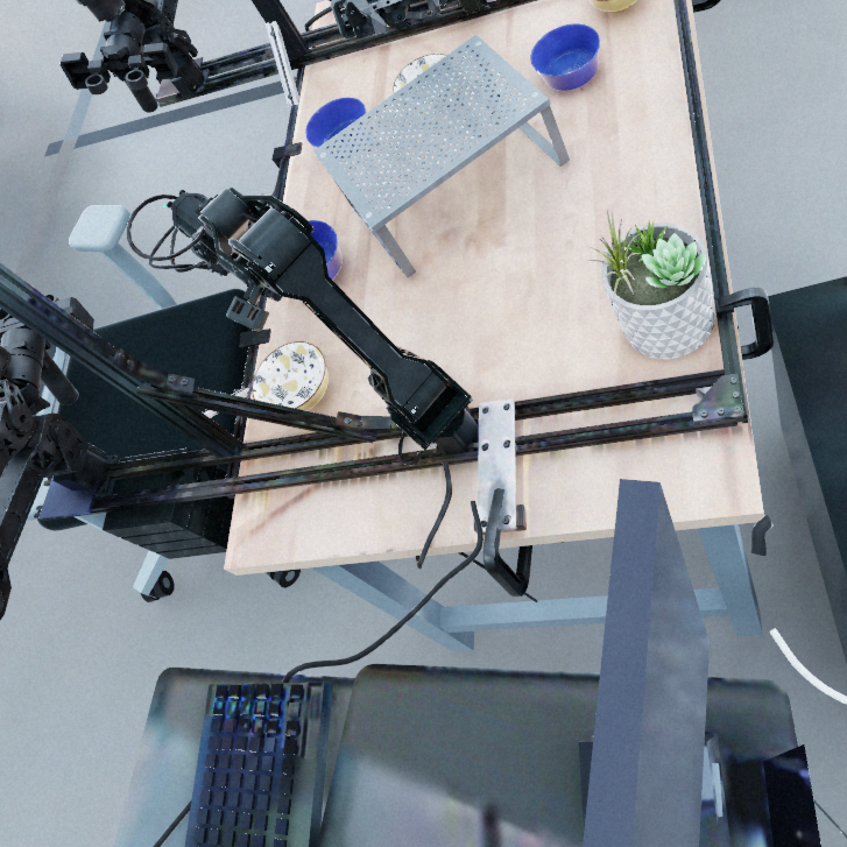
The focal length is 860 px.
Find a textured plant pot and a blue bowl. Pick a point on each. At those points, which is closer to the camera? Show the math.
Textured plant pot: at (661, 294), depth ≈ 106.1 cm
Blue bowl: at (572, 47), depth ≈ 146.7 cm
Depths: 106.1 < 146.7
Closer: textured plant pot
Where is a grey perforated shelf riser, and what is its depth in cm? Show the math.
Location: (477, 46)
Opposite edges: (358, 215), (535, 87)
Size in pixels = √((535 - 358)² + (215 - 87)²) = 218 px
Actual size ≈ 32.1 cm
Distance = focal length × actual size / size in pixels = 860 × 32.1 / 218 = 126.6 cm
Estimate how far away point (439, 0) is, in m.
1.282
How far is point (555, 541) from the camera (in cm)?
110.1
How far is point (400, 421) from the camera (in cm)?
107.2
